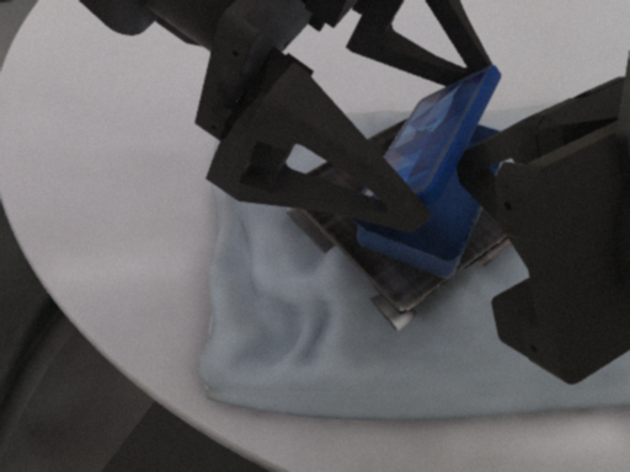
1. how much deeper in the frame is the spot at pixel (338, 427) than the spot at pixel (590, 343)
8.3 centimeters
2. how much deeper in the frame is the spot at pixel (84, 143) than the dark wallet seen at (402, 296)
11.9 centimeters
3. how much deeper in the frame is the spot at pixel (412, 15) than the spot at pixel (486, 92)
19.2 centimeters
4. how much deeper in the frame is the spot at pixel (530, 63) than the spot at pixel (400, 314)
13.6 centimeters
